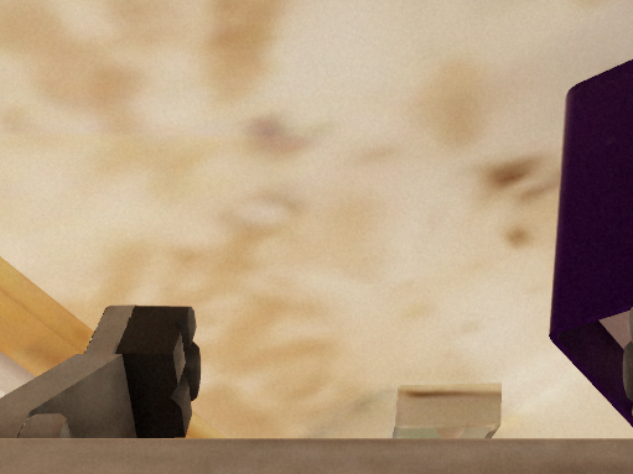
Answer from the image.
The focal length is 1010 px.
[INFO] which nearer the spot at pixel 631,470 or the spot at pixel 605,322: the spot at pixel 631,470
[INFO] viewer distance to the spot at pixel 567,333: 10.5 in
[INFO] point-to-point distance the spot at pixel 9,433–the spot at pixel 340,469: 2.0 in
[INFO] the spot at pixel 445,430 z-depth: 19.6 in
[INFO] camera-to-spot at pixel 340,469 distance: 4.9 in
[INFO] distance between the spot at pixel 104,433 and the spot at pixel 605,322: 6.7 in
